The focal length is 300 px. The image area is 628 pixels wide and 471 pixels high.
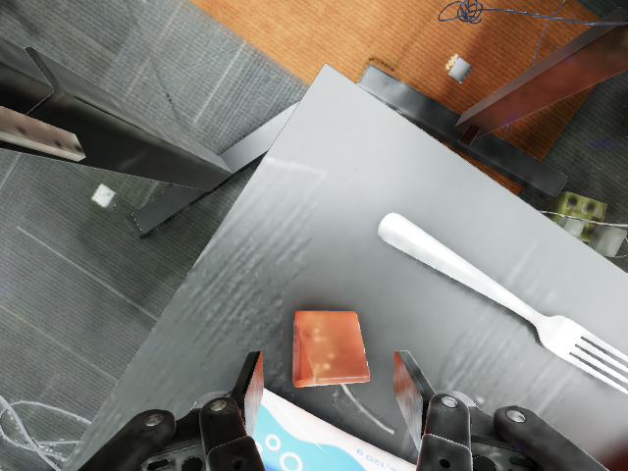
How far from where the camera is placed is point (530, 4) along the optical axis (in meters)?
0.851

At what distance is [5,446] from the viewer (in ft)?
3.174

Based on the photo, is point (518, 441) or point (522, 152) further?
point (522, 152)

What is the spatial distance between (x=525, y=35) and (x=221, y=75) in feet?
2.936

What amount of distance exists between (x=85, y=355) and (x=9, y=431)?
370 mm

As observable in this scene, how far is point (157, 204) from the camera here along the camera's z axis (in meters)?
0.858

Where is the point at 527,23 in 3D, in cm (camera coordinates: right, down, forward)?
(61.8, -61.6, 85.5)

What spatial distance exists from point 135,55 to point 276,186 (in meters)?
0.989

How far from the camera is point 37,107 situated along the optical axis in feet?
0.919

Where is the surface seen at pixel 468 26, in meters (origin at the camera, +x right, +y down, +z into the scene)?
(0.449, -0.608, 0.857)

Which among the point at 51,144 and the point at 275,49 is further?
the point at 275,49

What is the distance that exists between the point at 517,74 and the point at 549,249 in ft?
3.132

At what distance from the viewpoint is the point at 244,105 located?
878 mm

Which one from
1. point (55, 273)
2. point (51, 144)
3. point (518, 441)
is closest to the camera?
point (518, 441)

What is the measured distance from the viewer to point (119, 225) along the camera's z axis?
908 mm

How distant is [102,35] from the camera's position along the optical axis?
86.4 centimetres

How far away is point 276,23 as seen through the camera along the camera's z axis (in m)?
0.859

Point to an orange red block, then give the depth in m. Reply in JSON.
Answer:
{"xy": [339, 361], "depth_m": 0.153}
